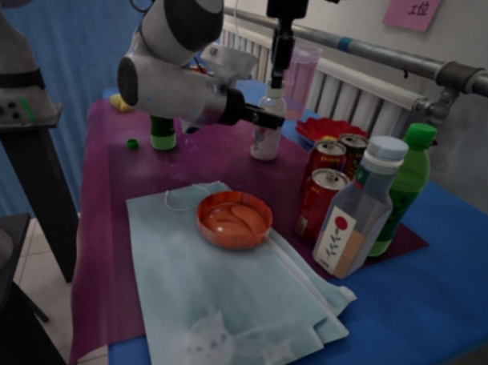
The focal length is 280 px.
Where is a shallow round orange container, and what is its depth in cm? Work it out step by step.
Location: (218, 224)
Opposite edges: (197, 220), (272, 220)
Size in the image = 272 - 197 = 75 px
Physical size: about 12.5 cm
Depth = focal length * physical size / size in the image = 280 * 12.5 / 75 = 46.7 cm
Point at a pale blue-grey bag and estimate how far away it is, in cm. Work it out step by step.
Location: (201, 282)
Opposite edges: (141, 311), (321, 278)
Size in the image = sqrt((321 - 141)^2 + (311 - 278)^2) = 183 px
Physical size: about 25.0 cm
Depth = focal length * physical size / size in the image = 280 * 25.0 / 183 = 38.3 cm
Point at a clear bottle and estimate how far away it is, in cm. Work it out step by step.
Location: (356, 222)
Opposite edges: (332, 198), (383, 226)
Size in the image = sqrt((383 - 332)^2 + (226 - 198)^2) = 58 px
Physical size: about 7.5 cm
Depth = focal length * physical size / size in the image = 280 * 7.5 / 58 = 36.2 cm
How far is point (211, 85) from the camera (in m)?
0.489
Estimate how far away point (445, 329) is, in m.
0.359
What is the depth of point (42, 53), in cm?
105.0
